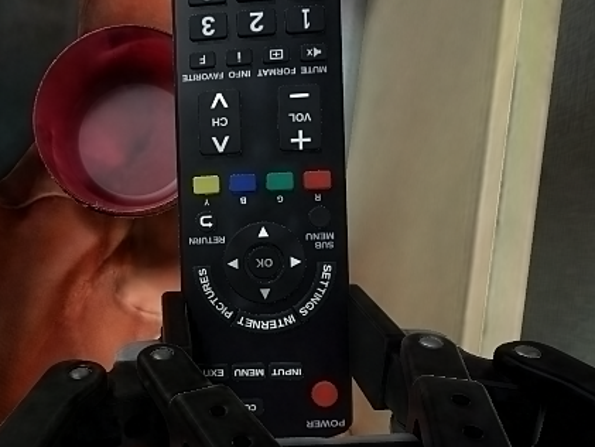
The distance between the lens and the surface at [246, 193] is 157 mm.
The surface at [281, 43] lies at roughly 163 mm from the camera.
As for the surface at [462, 13] and the surface at [57, 386], the farther away is the surface at [462, 13].
Judging by eye, the surface at [508, 113] is 261 mm from the camera.
The range from the camera to the surface at [561, 360] is 127 mm.
Measured from the camera, the surface at [194, 345] is 151 mm away.
The straight-line distance between the surface at [561, 360] and the surface at [194, 345] is 88 mm.
The direct distance between the surface at [281, 43] and the surface at [508, 113] works out to 134 mm.
